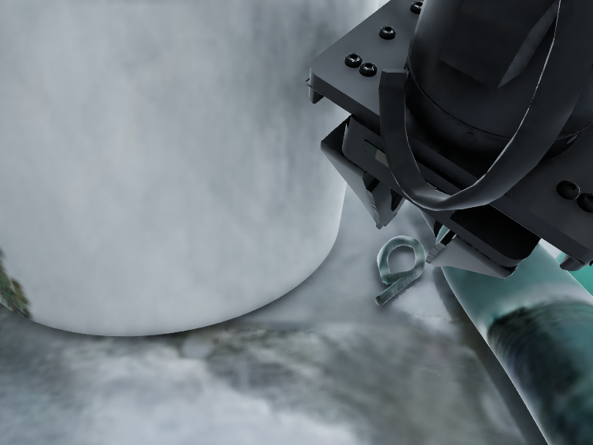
point (205, 440) distance from viewpoint ... 19.6 cm.
the looped rod at (381, 298) distance from viewpoint ... 26.6 cm.
point (75, 255) distance from viewpoint ... 20.4 cm.
point (167, 9) distance from viewpoint ... 14.9 cm.
point (457, 101) distance from viewpoint ... 11.4 cm.
